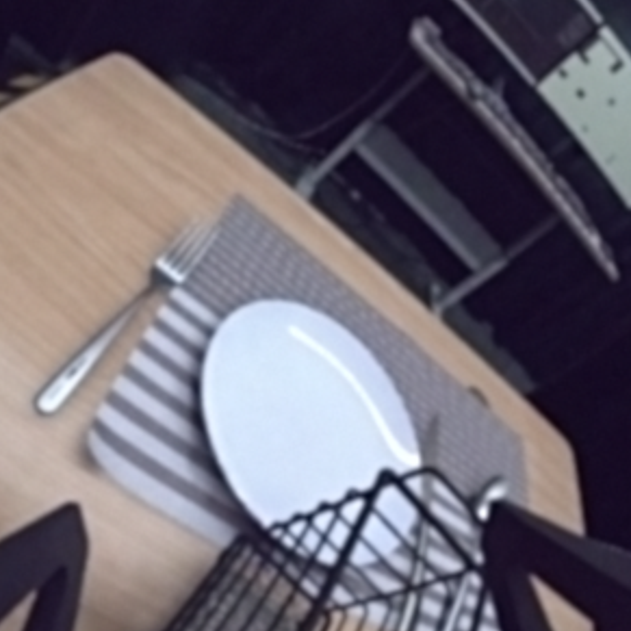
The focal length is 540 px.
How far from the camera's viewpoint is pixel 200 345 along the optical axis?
1.166ft

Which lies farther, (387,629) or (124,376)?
(387,629)

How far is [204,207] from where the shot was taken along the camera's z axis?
444 millimetres

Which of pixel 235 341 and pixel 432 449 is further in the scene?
pixel 432 449

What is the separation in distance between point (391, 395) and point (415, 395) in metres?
0.066

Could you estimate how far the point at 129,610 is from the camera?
0.750ft

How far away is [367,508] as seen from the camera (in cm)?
18.9

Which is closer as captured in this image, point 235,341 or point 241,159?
point 235,341

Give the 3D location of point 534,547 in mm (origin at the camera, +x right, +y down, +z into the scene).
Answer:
(42, 44, 90)

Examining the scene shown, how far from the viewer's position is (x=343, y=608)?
265 millimetres

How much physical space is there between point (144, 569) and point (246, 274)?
0.814ft

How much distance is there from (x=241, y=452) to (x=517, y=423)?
442mm

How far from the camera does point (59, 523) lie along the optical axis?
0.091 m

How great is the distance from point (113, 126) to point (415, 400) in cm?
36.8

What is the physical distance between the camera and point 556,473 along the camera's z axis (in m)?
0.655

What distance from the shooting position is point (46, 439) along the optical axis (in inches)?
9.76

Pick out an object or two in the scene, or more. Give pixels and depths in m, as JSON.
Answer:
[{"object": "silver fork", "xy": [165, 276], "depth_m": 0.365}]

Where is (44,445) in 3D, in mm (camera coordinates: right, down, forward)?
(-136, 68, 245)
